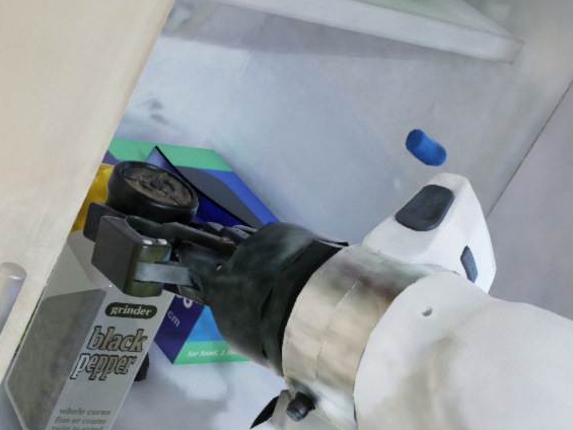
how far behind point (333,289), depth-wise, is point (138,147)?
428 millimetres
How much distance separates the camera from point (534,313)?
471 millimetres
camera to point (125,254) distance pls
562 millimetres
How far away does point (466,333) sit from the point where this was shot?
467 millimetres
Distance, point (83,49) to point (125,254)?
129 millimetres
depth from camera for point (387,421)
484 millimetres
